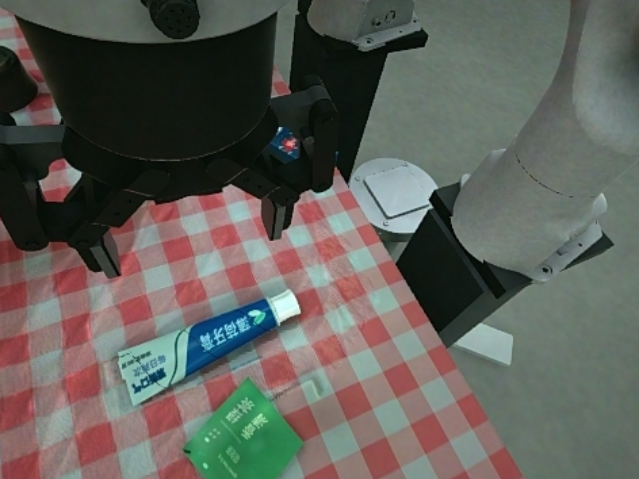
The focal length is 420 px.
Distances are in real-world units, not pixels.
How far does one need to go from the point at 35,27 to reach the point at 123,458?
0.410m

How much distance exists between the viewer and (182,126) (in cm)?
12.6

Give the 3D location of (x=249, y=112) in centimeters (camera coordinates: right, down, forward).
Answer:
(-2.3, -4.2, 14.0)

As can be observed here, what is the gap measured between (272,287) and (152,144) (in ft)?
1.294

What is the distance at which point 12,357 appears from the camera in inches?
17.06

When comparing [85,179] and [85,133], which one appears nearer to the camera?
[85,133]

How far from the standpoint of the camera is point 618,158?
15.48 inches

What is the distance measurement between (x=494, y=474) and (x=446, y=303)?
9.89 inches

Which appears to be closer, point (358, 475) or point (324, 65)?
point (358, 475)

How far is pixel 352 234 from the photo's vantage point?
0.570 m

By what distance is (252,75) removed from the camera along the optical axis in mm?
128

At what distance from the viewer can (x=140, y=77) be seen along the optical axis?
4.28 inches

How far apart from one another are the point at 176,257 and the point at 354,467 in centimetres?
30.7

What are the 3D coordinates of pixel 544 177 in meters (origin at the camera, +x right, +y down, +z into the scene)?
(0.236, -0.064, 0.440)

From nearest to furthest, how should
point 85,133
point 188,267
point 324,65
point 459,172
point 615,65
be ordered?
1. point 85,133
2. point 615,65
3. point 188,267
4. point 324,65
5. point 459,172

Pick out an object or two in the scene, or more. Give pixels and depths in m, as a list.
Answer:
- green packet [240, 428]: 0.422 m

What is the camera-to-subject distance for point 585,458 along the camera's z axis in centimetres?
116.1

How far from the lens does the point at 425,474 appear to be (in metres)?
0.429
